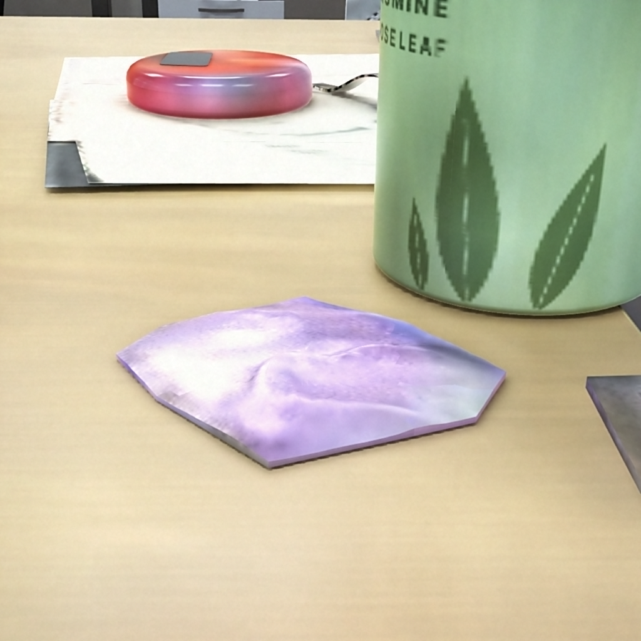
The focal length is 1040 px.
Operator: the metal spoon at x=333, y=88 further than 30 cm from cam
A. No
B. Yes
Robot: B. Yes
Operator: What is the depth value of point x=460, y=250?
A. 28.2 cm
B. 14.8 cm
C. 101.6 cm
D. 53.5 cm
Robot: A. 28.2 cm
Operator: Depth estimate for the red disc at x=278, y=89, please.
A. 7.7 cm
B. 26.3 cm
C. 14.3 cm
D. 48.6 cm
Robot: D. 48.6 cm
